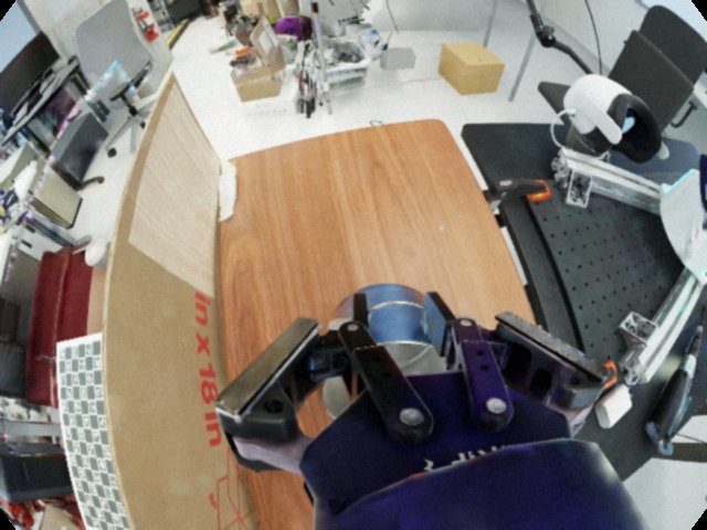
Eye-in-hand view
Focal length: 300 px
Tell me the distance between the camera and the headset at (601, 116). Answer in mm. Its depth is about 257 mm.
please estimate depth for the white power adapter at (616, 405)
Answer in mm. About 229 mm.
At what distance from the camera does the spot at pixel (264, 456) appear, in mm? Roughly 74 mm from the viewpoint.
What distance is the spot at pixel (390, 431) from the camera at, in mm? Somewhere near 70 mm.
Determine whether the spot at pixel (414, 216) is located at a distance greater than 270 mm from the camera. (yes/no) yes
Which one is closer to the lens, the spot at pixel (336, 170) or the spot at pixel (467, 383), in this image? The spot at pixel (467, 383), by the look of it.
Taking 200 mm as the threshold, is the spot at pixel (415, 188) beyond it from the camera? (yes/no) yes
